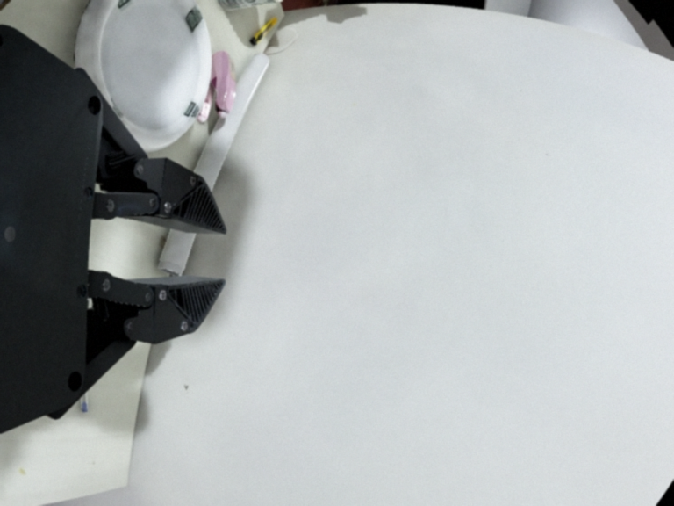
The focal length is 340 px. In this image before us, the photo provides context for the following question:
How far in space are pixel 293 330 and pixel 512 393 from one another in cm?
25.4

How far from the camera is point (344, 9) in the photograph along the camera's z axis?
0.597 metres

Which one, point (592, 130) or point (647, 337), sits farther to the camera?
point (592, 130)

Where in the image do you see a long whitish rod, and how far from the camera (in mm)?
[222, 127], 464 mm

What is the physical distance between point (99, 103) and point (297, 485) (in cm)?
37.6

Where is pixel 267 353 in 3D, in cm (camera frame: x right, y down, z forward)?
(-8.1, 11.6, 37.7)

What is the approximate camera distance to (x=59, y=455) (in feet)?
0.754

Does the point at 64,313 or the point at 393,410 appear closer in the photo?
the point at 64,313

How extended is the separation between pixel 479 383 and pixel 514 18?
2.245 feet

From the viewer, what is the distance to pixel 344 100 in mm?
505

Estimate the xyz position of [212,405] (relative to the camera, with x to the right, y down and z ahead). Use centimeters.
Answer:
(-14.7, 18.0, 35.8)

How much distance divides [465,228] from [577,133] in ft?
0.826

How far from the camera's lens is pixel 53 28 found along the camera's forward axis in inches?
7.16

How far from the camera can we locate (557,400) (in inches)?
11.37

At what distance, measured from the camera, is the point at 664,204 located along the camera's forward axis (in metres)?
0.331

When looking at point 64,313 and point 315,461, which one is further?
point 315,461

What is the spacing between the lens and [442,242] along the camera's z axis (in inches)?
15.23

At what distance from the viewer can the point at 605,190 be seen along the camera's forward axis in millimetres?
359
